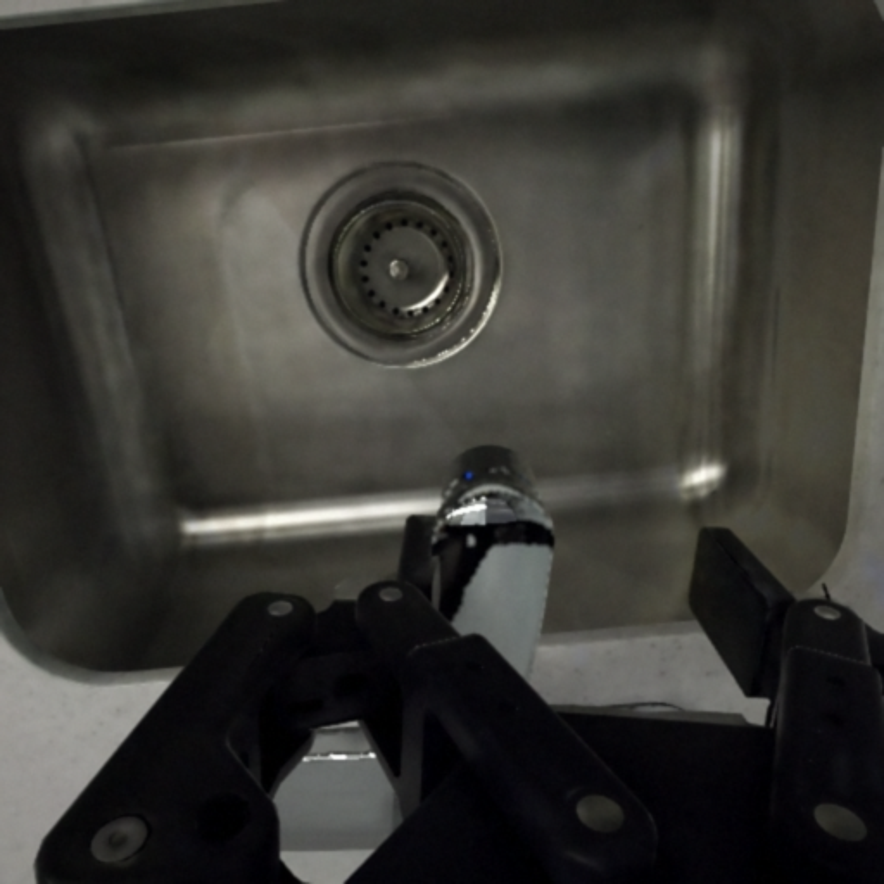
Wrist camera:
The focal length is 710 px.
The sink drain strainer is approximately 7.9 centimeters in width.
